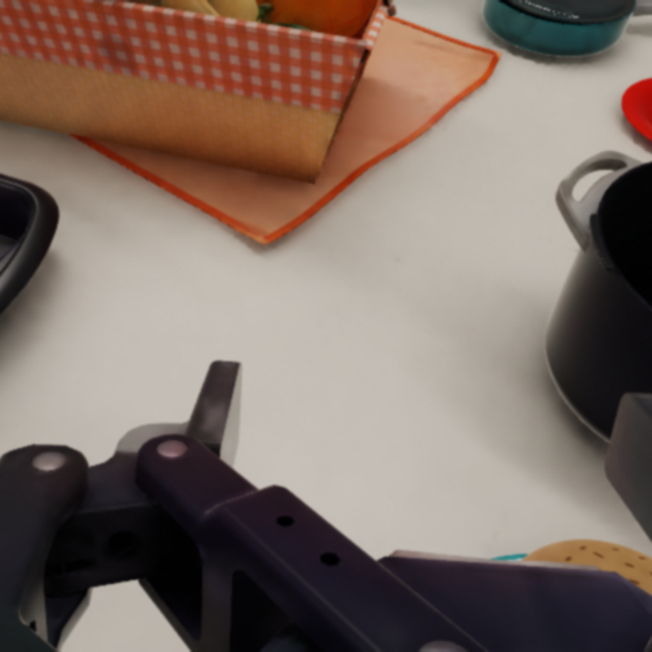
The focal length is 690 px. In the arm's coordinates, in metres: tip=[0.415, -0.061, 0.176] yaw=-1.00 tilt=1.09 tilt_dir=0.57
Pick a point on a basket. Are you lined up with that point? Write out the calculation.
Basket: at (182, 93)
Spot straight below the gripper: (364, 577)
Error right in the image ≈ -0.103 m
Error up in the image ≈ 0.239 m
Image right, in the arm's axes = (cos(yaw), sin(yaw)) = (cos(-1.00), sin(-1.00)) = (0.540, -0.841)
Image up, in the arm's axes = (-sin(yaw), cos(yaw)) = (0.841, 0.540)
Move = error right · image right + error up · image up = -0.103 · (0.540, -0.841) + 0.239 · (0.841, 0.540) = (0.145, 0.216) m
Goal = tip + move = (0.415, -0.061) + (0.145, 0.216) = (0.560, 0.155) m
Length of the move = √(0.145² + 0.216²) = 0.260 m
Lined up (within 0.02 m)? 0.260 ≥ 0.02, so no
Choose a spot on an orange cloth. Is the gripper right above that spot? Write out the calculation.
Orange cloth: at (383, 120)
Spot straight below the gripper: (364, 577)
Error right in the image ≈ 0.016 m
Error up in the image ≈ 0.310 m
Image right, in the arm's axes = (cos(yaw), sin(yaw)) = (cos(-1.00), sin(-1.00)) = (0.540, -0.841)
Image up, in the arm's axes = (-sin(yaw), cos(yaw)) = (0.841, 0.540)
Move = error right · image right + error up · image up = 0.016 · (0.540, -0.841) + 0.310 · (0.841, 0.540) = (0.269, 0.154) m
Goal = tip + move = (0.415, -0.061) + (0.269, 0.154) = (0.684, 0.093) m
Length of the move = √(0.269² + 0.154²) = 0.310 m
Lined up (within 0.02 m)? 0.310 ≥ 0.02, so no
